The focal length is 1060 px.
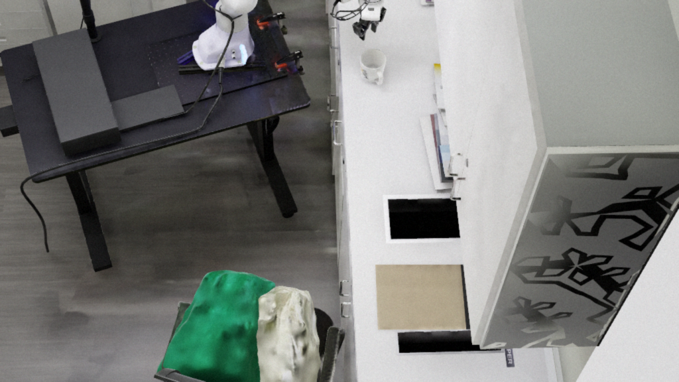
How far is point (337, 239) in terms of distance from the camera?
4313 mm

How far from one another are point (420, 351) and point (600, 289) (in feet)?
4.429

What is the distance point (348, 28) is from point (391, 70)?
0.251m

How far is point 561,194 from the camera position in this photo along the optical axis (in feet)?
6.936

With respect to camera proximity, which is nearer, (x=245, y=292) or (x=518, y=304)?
(x=518, y=304)

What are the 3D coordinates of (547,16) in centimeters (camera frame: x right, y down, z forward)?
(42.5, -35.7, 216.9)

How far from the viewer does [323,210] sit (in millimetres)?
4522

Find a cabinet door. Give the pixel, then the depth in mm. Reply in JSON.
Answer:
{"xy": [498, 184], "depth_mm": 2370}

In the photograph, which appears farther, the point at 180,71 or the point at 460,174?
the point at 180,71

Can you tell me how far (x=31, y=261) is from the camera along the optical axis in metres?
4.353

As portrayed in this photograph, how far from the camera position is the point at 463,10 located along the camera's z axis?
2801mm

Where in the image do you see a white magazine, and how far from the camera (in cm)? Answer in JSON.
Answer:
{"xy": [436, 179], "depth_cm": 358.5}

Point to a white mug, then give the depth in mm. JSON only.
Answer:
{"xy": [374, 72], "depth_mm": 3750}

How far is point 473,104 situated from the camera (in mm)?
2681

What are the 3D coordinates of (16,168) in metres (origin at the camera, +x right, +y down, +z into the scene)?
(-1.395, -0.096, 4.590)

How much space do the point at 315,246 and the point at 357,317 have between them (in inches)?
44.59

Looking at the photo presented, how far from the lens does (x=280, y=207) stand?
4.433 metres

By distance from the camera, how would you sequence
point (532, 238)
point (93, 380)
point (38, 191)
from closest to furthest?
point (532, 238) → point (93, 380) → point (38, 191)

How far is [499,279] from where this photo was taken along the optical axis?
245.0 cm

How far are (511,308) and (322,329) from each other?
1.216m
